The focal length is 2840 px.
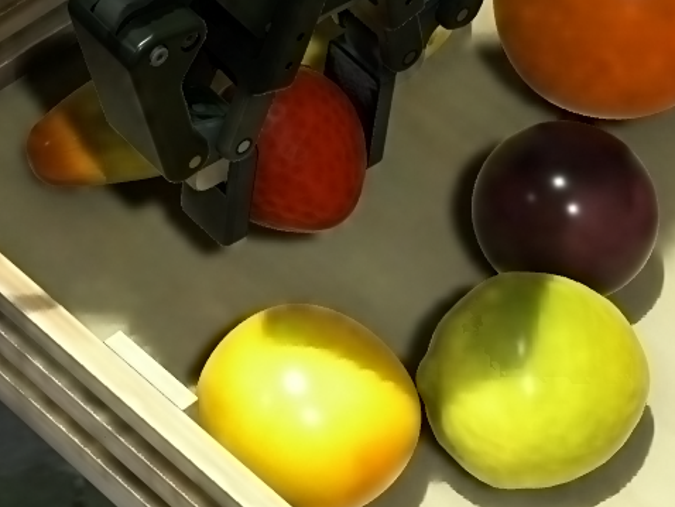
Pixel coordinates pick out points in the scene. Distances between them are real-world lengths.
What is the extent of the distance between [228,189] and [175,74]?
0.069 meters

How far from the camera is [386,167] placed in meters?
0.838

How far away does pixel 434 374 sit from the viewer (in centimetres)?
74.3

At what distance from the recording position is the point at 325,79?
30.60 inches

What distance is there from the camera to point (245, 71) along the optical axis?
2.372 feet

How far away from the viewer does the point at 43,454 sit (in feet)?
5.526

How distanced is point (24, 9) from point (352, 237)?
121mm

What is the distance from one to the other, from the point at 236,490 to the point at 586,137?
0.492 ft

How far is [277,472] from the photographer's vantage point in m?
0.721

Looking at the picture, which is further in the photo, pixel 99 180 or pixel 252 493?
pixel 99 180

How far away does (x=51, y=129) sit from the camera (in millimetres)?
815

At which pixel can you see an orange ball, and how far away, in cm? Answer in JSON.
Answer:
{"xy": [576, 0], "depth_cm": 80.1}

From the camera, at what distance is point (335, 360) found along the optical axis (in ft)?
2.376

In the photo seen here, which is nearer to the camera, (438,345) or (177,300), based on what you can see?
(438,345)

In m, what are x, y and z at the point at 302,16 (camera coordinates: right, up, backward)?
(-0.009, 0.059, -0.709)

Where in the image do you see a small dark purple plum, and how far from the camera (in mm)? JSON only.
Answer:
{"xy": [535, 197], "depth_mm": 768}

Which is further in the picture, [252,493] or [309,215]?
[309,215]

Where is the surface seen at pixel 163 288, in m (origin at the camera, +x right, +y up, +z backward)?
(-0.050, -0.010, -0.807)

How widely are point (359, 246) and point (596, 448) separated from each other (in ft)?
0.366
